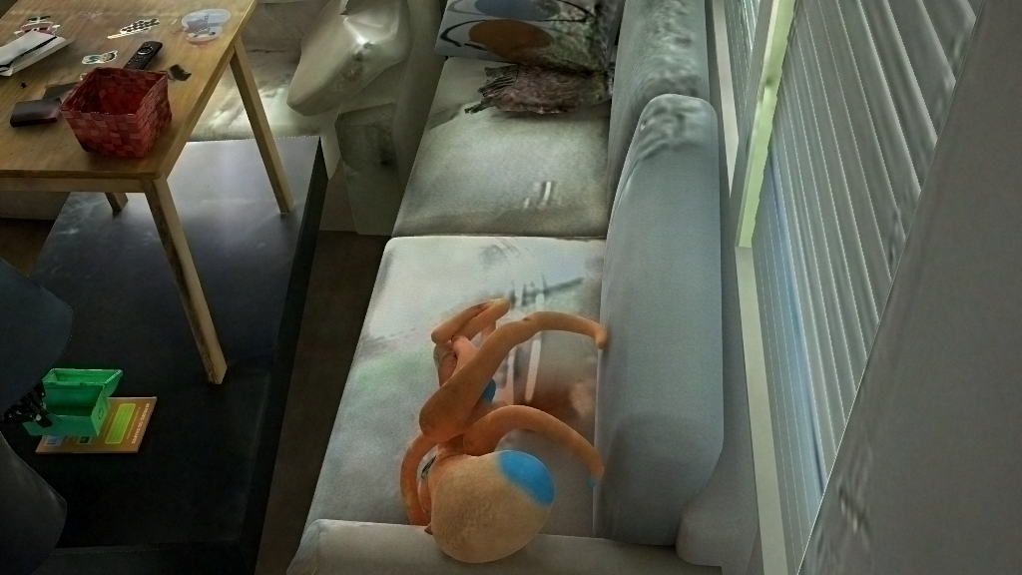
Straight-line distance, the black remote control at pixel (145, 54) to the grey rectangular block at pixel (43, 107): 0.2 m.
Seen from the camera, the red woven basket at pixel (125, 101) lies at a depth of 1.6 m.
